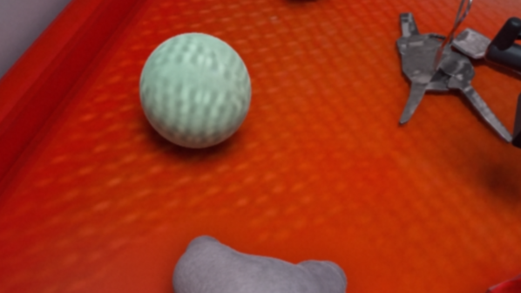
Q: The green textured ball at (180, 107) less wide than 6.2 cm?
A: Yes
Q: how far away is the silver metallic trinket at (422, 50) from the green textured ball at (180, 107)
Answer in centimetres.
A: 14.5 cm
